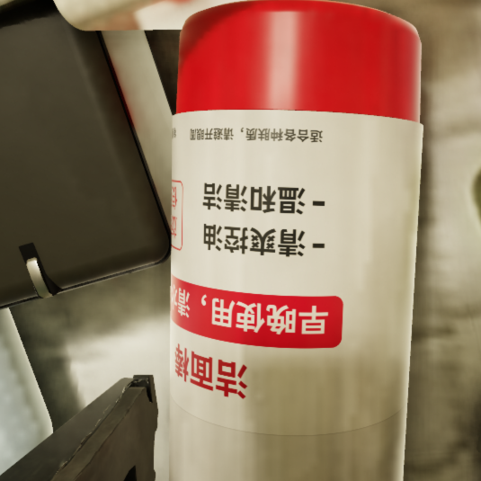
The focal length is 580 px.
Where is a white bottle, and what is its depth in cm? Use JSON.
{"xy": [267, 289], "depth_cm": 7.0}
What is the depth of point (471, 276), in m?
0.101
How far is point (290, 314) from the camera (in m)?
0.070
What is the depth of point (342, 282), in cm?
7.1
